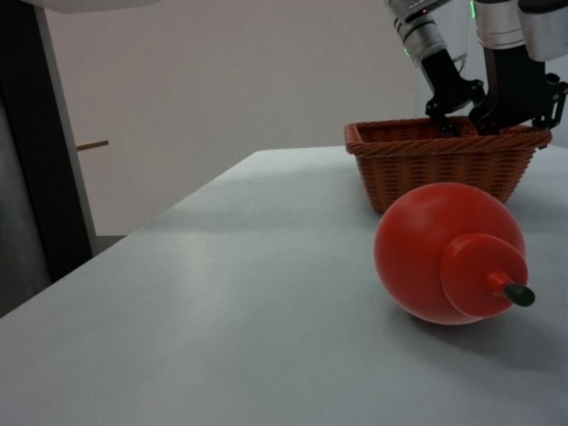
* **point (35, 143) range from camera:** 47.5cm
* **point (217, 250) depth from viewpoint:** 37.4cm
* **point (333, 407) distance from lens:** 17.5cm
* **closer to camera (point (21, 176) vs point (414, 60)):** point (21, 176)
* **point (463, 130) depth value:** 61.0cm
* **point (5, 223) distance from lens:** 43.7cm
